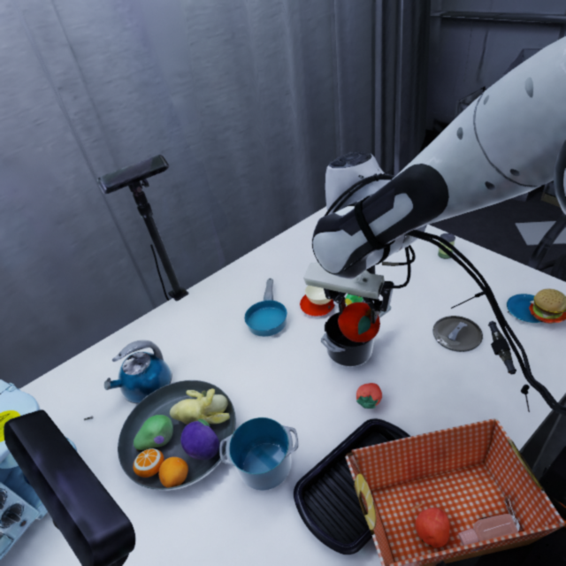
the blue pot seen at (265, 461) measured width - 5 inches.
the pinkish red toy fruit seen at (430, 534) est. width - 2 inches.
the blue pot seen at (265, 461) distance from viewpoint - 35 inches.
